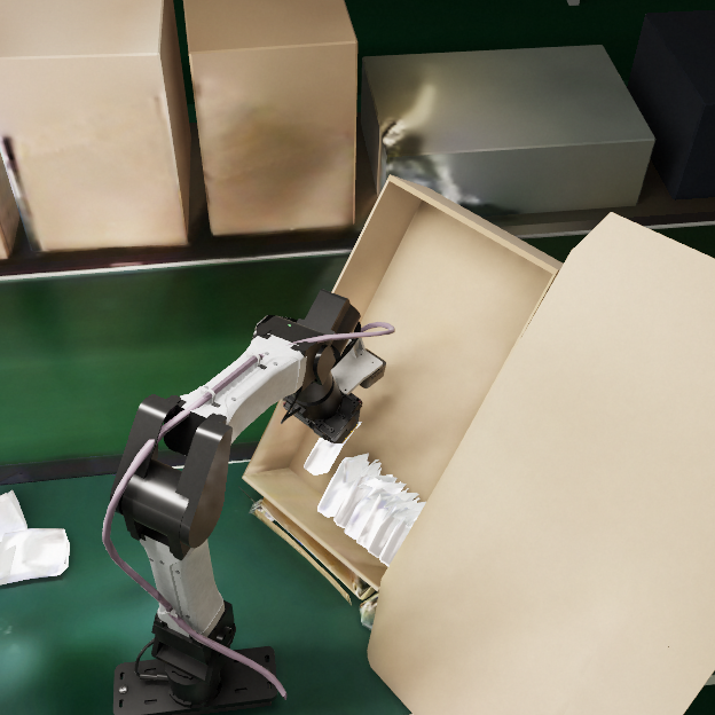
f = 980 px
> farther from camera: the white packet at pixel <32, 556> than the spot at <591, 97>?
No
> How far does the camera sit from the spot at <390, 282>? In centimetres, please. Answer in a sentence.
The spot at <390, 282> appears at a camera distance of 137 centimeters.
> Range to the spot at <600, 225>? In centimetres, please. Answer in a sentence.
Relative to the camera, the spot at <600, 225> sits at a depth of 111 centimeters.
